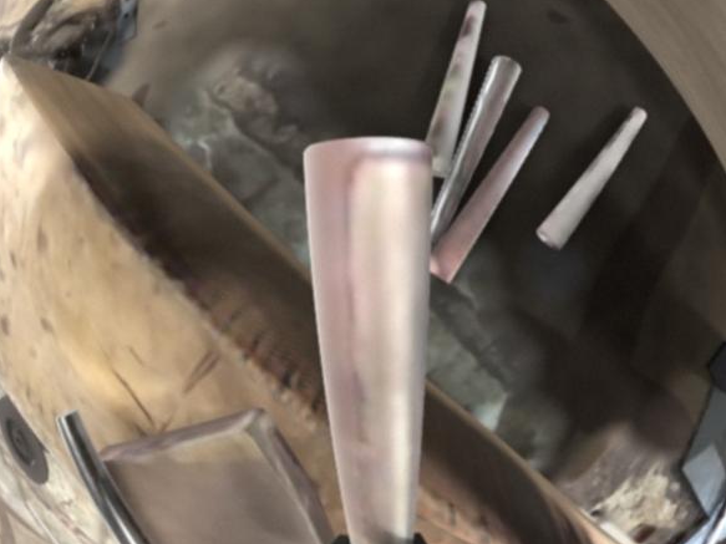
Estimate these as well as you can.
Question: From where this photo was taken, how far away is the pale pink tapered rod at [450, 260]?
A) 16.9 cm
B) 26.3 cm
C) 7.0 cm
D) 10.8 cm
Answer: B) 26.3 cm

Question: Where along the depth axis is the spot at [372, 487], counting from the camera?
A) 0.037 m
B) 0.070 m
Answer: B) 0.070 m

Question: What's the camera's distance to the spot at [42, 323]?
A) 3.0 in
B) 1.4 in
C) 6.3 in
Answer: C) 6.3 in

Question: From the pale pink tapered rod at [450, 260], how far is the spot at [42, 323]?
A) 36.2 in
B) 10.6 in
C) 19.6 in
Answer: B) 10.6 in

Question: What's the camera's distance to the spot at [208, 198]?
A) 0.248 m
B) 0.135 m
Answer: A) 0.248 m

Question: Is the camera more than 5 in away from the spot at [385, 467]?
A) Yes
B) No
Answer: B) No

